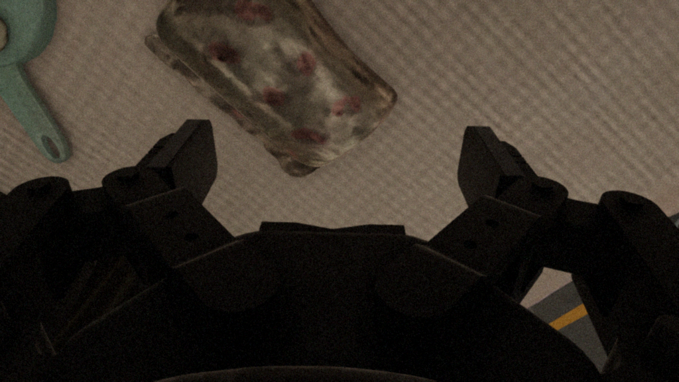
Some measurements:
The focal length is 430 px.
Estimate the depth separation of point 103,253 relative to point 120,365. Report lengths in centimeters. It's 4.6 centimetres deeper.
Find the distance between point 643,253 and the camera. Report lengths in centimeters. 8.4 centimetres from the camera.
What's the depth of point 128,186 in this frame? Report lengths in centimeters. It's 10.2 centimetres away.
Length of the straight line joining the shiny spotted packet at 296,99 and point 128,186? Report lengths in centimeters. I get 17.7 centimetres.
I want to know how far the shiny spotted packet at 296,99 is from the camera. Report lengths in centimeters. That's 26.9 centimetres.
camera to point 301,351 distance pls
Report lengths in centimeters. Maybe 6.4 centimetres.
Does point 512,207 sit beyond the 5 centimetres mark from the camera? Yes
